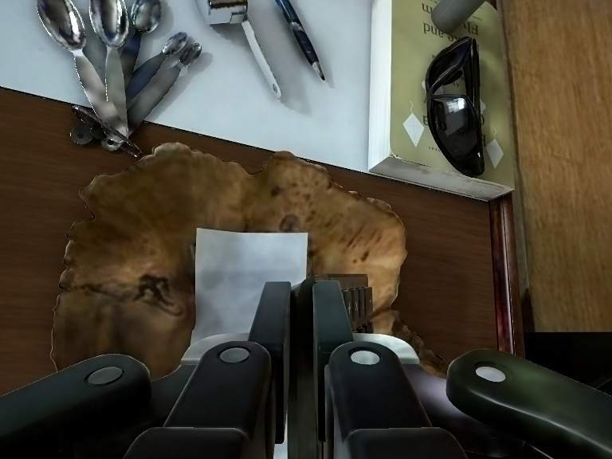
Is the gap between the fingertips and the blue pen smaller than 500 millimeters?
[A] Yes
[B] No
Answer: [A] Yes
